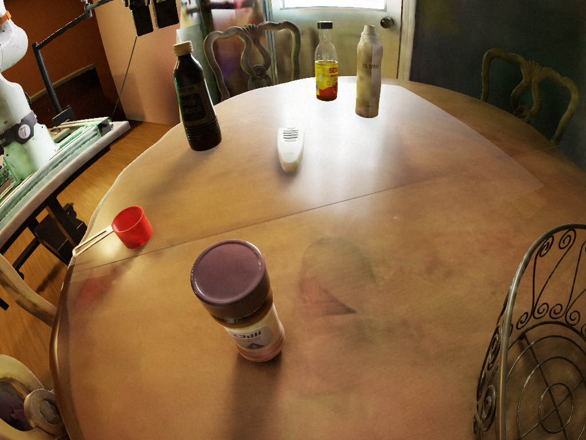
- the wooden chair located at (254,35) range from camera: 1085 mm
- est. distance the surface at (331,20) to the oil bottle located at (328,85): 953 mm
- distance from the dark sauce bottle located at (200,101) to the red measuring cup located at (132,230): 257 mm
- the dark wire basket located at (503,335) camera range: 113 mm
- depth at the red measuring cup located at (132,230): 310 mm
